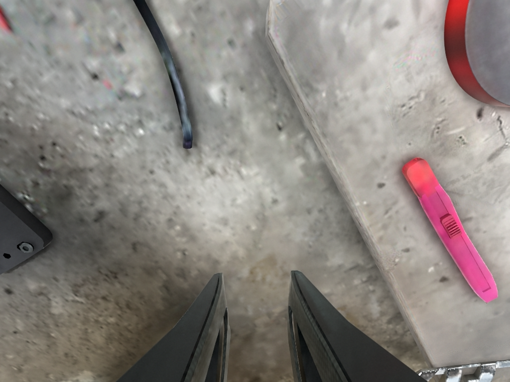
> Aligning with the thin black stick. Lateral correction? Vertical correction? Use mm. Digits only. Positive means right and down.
[-58, -103]
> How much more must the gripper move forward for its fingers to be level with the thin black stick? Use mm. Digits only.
103
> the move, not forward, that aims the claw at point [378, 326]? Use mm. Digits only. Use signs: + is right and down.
[129, 158]
